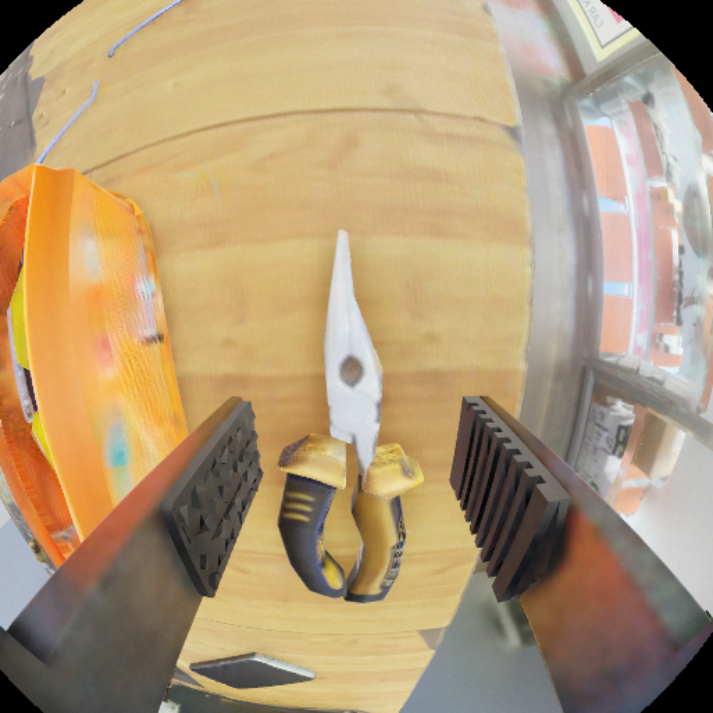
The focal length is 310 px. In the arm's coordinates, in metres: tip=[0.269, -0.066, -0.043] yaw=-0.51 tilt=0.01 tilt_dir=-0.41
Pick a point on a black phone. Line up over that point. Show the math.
Black phone: at (270, 670)
Where the gripper would land: (357, 392)
Error right in the image: about -0.075 m
Error up in the image: about -0.285 m
Image right, in the arm's axes = (cos(yaw), sin(yaw)) = (cos(-0.51), sin(-0.51)) = (0.873, -0.488)
Image up, in the arm's axes = (-sin(yaw), cos(yaw)) = (0.488, 0.873)
Move = error right * image right + error up * image up = -0.075 * (0.873, -0.488) + (-0.285) * (0.488, 0.873) = (-0.205, -0.212) m
New position = tip + move = (0.269, -0.066) + (-0.205, -0.212) = (0.064, -0.278) m
Distance to move = sqrt((-0.205)^2 + (-0.212)^2) = 0.295 m
Lined up before moving (within 0.02 m)? 0.295 >= 0.02, so no
